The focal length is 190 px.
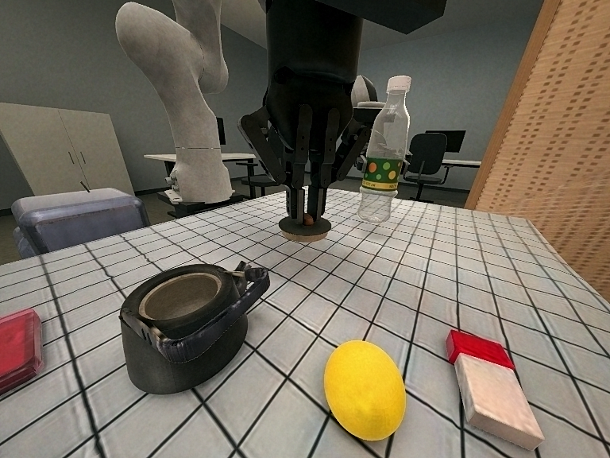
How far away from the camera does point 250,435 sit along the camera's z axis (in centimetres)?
12.3

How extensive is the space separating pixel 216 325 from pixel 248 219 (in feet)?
1.244

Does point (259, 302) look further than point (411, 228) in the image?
No

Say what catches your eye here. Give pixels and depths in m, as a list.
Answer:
- clear plastic bottle (387, 140): 0.309 m
- black lid (289, 229): 0.202 m
- black kettle (188, 310): 0.208 m
- yellow ball (365, 378): 0.112 m

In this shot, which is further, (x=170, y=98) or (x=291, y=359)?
(x=170, y=98)

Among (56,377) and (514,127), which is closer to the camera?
(56,377)

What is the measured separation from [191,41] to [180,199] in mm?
353

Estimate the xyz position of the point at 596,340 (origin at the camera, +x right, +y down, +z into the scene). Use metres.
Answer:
(0.294, 0.112, 0.196)

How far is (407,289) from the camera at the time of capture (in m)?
0.257

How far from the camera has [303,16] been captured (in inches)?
4.88

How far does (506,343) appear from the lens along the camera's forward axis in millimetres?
190

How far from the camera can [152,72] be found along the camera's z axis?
0.391 metres

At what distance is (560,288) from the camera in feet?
0.879

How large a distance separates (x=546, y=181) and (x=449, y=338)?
0.750 meters

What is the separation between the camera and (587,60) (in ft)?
1.608

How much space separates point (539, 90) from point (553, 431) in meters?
0.855

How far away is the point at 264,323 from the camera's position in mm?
201

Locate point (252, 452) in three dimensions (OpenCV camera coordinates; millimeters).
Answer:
(-32, 134, 116)
